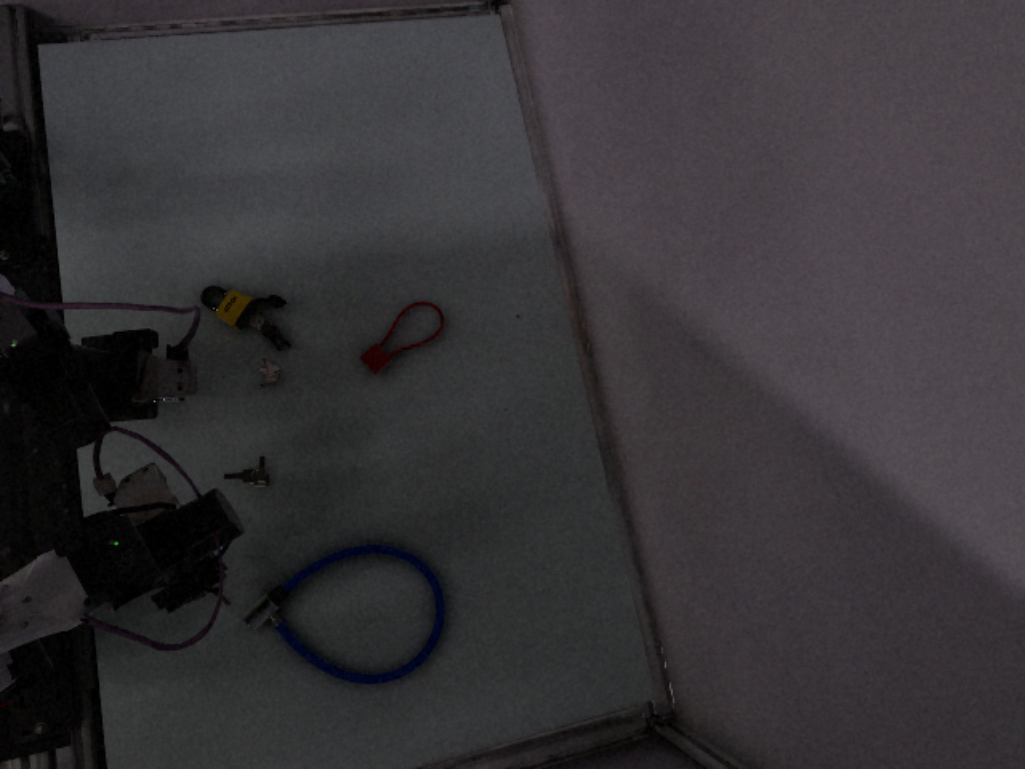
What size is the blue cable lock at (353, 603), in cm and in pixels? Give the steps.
True span ≈ 20.5 cm
Endpoints: (299, 571), (432, 651)
Span in pixels = √((432 - 299)² + (651 - 571)²) = 155 px
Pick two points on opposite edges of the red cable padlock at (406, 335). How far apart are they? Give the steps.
True span ≈ 14.0 cm
Endpoints: (371, 371), (436, 306)
Span in pixels = √((436 - 371)² + (371 - 306)²) = 92 px
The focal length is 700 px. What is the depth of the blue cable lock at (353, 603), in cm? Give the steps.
Depth = focal length × true span / span in pixels = 700 × 20.5 / 155 = 92.6 cm
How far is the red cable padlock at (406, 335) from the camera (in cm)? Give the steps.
Depth = focal length × true span / span in pixels = 700 × 14.0 / 92 = 106.5 cm
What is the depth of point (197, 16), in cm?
113.5
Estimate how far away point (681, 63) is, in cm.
67.6
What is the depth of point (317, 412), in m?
0.989
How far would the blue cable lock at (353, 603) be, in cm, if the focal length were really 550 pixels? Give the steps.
Depth = focal length × true span / span in pixels = 550 × 20.5 / 155 = 72.7 cm
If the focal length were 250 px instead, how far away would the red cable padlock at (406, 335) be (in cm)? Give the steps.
Depth = focal length × true span / span in pixels = 250 × 14.0 / 92 = 38.0 cm
